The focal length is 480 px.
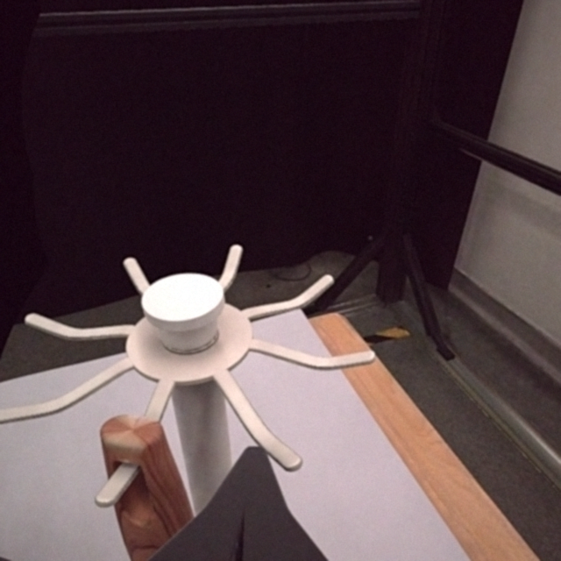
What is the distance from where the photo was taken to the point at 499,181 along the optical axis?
5.455 ft

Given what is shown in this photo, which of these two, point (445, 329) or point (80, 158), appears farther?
point (445, 329)

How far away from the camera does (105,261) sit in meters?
1.81

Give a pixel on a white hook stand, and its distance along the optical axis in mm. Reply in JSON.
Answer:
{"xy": [159, 347], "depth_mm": 152}

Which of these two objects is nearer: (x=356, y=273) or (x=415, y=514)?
(x=415, y=514)

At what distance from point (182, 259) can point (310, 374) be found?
52.80 inches

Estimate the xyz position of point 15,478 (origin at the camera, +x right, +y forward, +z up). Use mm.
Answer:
(-318, 579, -237)

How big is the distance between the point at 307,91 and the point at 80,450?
1519 mm

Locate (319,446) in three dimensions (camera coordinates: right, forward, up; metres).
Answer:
(0.050, 0.614, -0.211)

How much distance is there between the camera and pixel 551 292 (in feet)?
5.07

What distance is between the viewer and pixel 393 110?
1.78 meters

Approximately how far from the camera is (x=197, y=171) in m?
1.80

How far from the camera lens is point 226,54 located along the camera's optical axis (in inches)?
64.20

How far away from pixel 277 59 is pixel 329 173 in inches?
20.53

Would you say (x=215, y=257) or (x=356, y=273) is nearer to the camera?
(x=356, y=273)

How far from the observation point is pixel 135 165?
67.13 inches

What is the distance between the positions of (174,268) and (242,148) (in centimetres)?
55.6

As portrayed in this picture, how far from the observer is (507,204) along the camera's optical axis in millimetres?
1646
